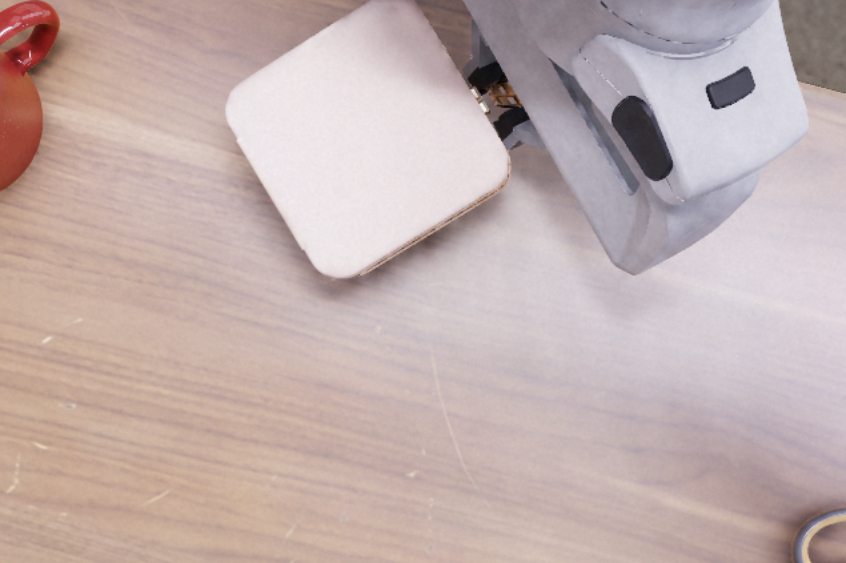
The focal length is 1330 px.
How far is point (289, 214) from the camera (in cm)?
58.4
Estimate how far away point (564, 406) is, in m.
0.66
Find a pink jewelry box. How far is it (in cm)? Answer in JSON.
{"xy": [380, 139], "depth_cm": 57.9}
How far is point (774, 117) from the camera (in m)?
0.48
